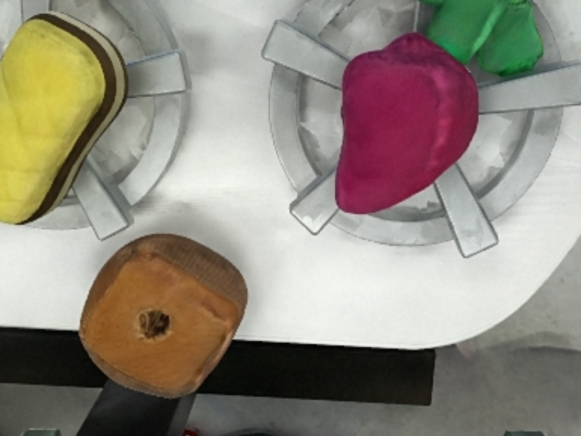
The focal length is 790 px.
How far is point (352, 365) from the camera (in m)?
0.863
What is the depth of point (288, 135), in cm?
36.2
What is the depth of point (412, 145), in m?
0.311
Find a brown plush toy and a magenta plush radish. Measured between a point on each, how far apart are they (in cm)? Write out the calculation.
Brown plush toy: pixel (199, 296), depth ≈ 34.8 cm
Magenta plush radish: pixel (415, 83), depth ≈ 30.5 cm
Difference in the image plane ≈ 12.0 cm
Depth difference = 34.8 - 30.5 = 4.3 cm
Straight-line distance = sqrt(difference in the image plane^2 + depth difference^2) = sqrt(12.0^2 + 4.3^2) = 12.7 cm
